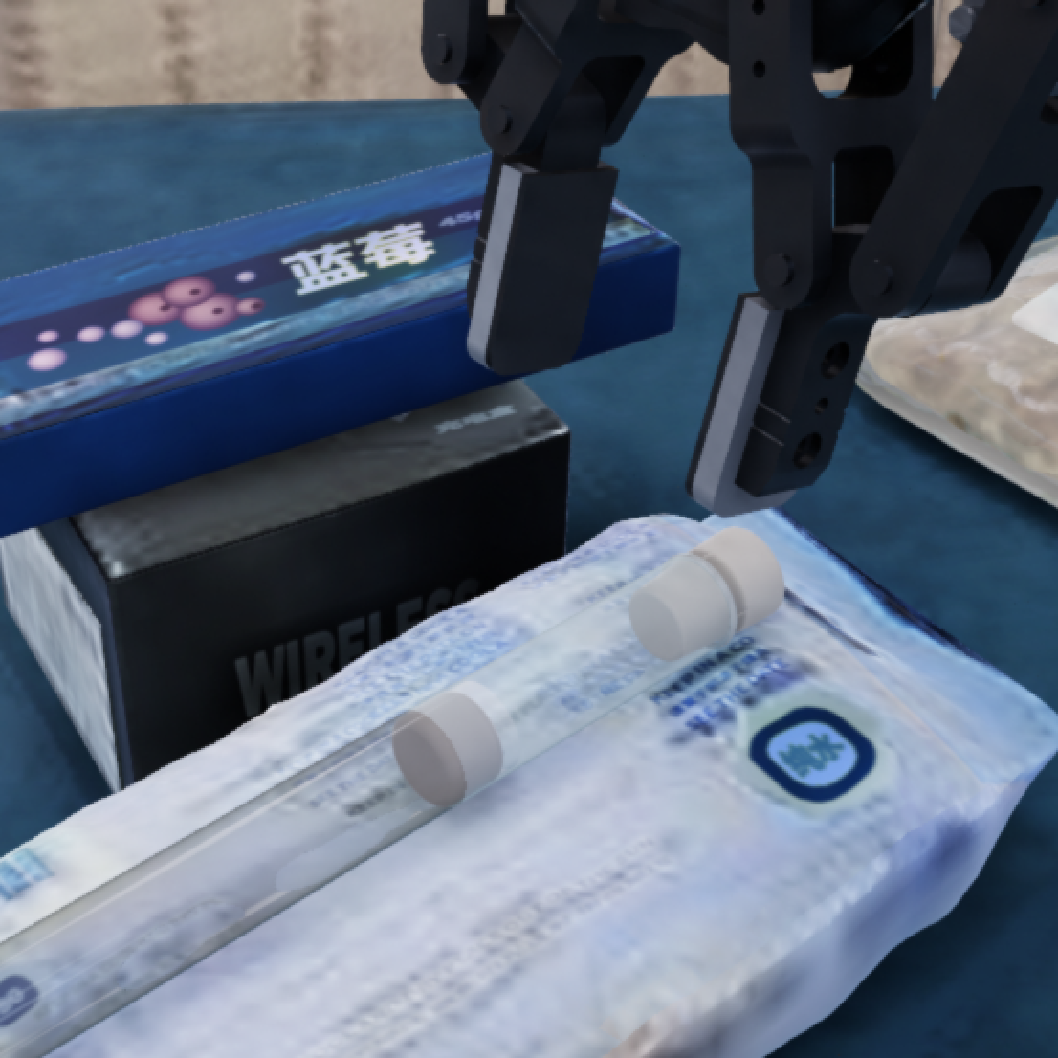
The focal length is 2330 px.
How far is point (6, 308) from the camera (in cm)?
49.3
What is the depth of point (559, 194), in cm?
40.3
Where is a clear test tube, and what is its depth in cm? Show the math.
Position in the image: (320, 838)
Opposite edges: (279, 784), (336, 879)
Apparent size = sqrt((336 - 279)^2 + (879 - 784)^2) = 111 px
Physical size: about 2.0 cm
Depth = focal length * physical size / apparent size = 2330 * 2.0 / 111 = 42.0 cm
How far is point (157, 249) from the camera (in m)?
0.512
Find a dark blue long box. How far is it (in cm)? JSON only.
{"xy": [138, 345], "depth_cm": 48.2}
